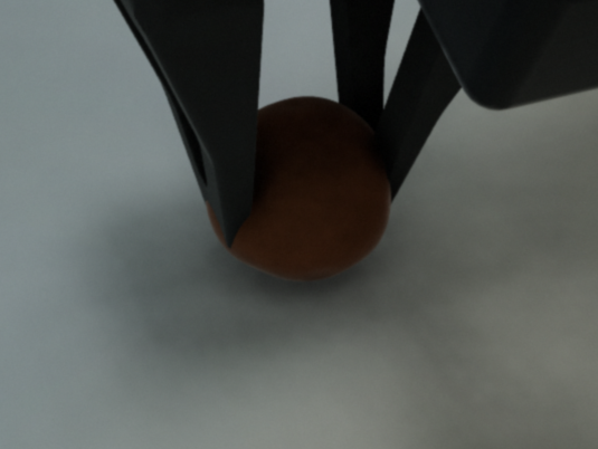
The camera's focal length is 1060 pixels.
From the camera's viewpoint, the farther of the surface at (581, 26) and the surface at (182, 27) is the surface at (182, 27).
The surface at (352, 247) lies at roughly twenty-two centimetres from the camera.
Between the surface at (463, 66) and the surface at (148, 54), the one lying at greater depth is the surface at (148, 54).
